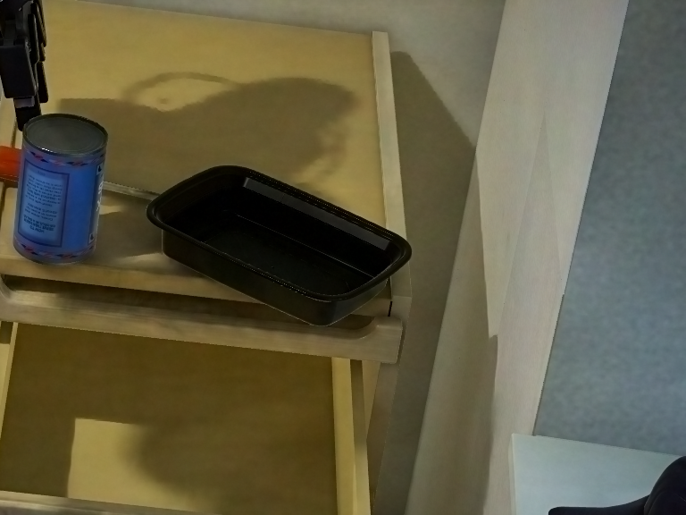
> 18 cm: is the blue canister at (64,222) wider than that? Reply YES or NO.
NO.
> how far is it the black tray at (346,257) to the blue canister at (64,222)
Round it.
About 26 cm, straight-line.
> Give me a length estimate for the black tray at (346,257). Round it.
My estimate is 22 cm.
